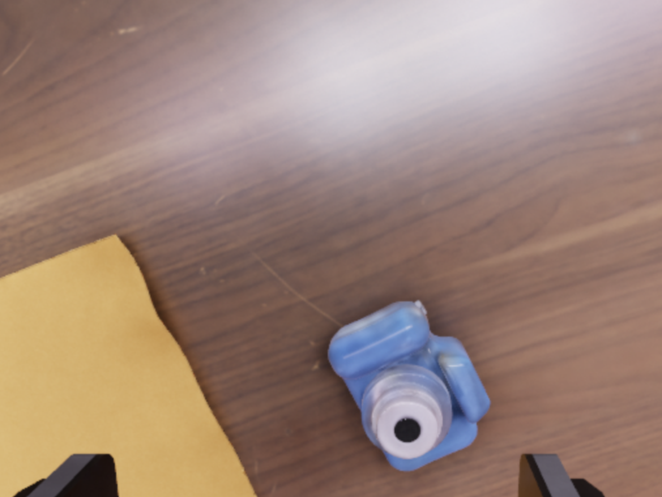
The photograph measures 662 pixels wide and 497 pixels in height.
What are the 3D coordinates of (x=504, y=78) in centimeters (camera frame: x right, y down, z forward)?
(8.0, -7.7, 27.9)

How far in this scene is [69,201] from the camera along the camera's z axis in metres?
0.31

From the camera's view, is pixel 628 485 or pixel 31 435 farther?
pixel 31 435

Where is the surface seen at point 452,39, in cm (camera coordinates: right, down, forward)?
(5.5, -9.4, 27.8)

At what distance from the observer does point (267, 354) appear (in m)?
0.31

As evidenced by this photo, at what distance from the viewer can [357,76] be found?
0.29 m

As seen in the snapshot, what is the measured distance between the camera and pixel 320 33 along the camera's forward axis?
285 millimetres

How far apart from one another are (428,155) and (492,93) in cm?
4.0

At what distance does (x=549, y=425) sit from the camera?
30.4 centimetres

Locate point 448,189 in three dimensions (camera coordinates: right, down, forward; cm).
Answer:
(5.6, -2.8, 29.0)

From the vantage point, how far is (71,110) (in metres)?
0.30

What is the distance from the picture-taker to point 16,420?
0.33 meters

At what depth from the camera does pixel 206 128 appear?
0.30 metres

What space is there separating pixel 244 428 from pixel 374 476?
0.240 ft

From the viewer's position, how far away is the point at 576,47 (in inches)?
10.74

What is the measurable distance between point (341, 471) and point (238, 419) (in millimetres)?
61

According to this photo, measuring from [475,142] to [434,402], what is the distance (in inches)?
4.80

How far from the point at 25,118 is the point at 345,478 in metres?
0.24

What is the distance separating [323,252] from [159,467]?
0.482 ft

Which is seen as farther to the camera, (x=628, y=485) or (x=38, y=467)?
(x=38, y=467)
